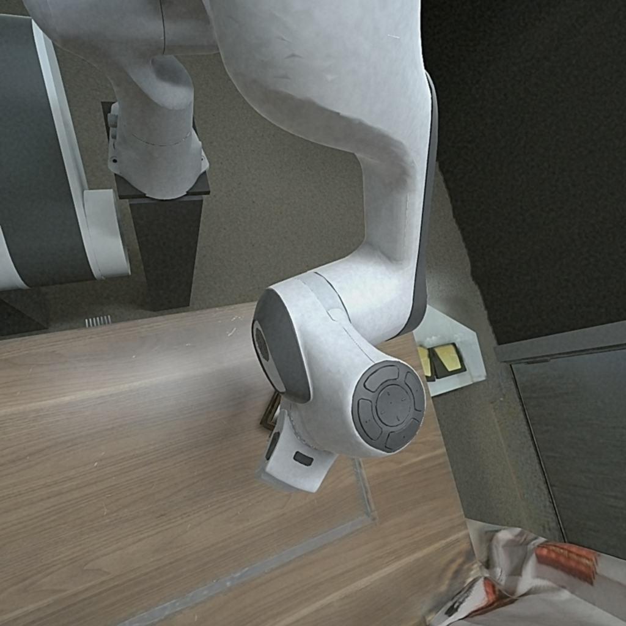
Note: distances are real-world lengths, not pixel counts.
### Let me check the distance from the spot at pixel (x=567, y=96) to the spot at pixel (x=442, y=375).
approximately 1.26 m

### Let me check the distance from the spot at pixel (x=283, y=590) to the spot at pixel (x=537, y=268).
approximately 1.73 m

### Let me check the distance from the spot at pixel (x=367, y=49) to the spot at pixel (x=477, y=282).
approximately 2.13 m

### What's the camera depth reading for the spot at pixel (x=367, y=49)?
approximately 0.18 m

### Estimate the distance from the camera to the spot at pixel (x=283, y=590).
approximately 0.64 m

